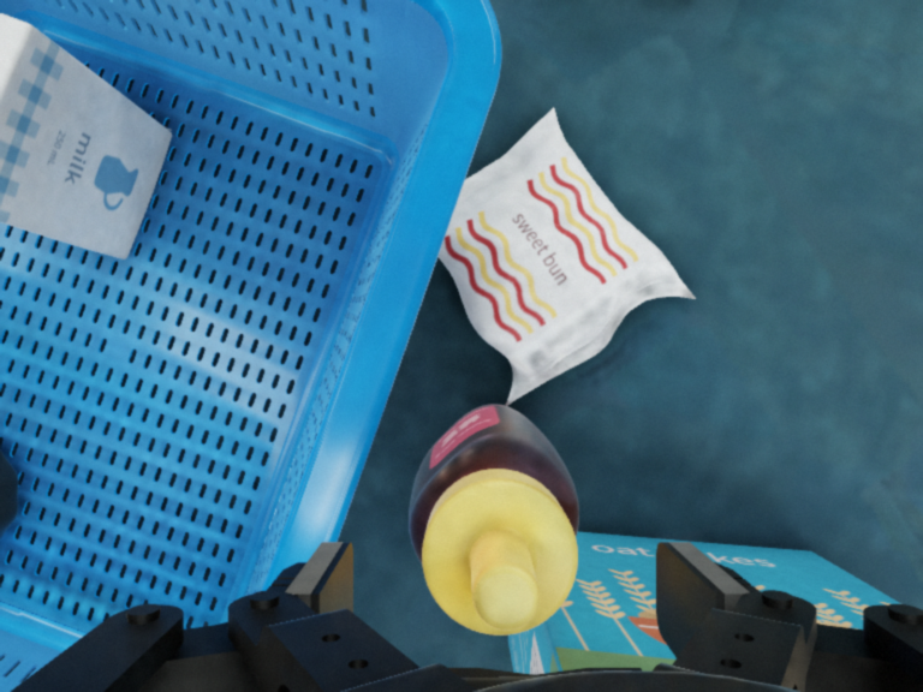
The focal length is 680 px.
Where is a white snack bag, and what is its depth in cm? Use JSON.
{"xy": [518, 226], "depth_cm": 29.1}
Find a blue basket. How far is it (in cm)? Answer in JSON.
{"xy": [301, 487], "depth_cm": 21.7}
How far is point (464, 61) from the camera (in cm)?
21.6
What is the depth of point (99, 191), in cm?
28.2
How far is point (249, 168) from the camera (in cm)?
31.9
